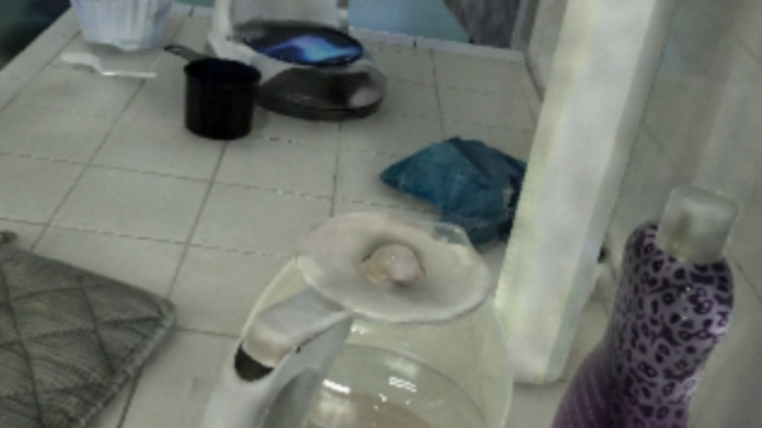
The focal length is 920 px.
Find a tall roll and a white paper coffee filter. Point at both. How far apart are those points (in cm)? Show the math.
Tall roll: pixel (562, 240), depth ≈ 57.2 cm
White paper coffee filter: pixel (148, 10), depth ≈ 107.3 cm
Difference in the image plane ≈ 43.5 cm
Depth difference = 107.3 - 57.2 = 50.1 cm
Total distance = sqrt(difference in the image plane^2 + depth difference^2) = sqrt(43.5^2 + 50.1^2) = 66.3 cm
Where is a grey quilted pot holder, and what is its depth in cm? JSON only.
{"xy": [42, 373], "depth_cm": 55.6}
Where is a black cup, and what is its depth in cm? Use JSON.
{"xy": [228, 81], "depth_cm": 94.9}
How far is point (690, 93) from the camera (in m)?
0.68
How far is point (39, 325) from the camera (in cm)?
59.4
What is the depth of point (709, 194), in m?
0.38
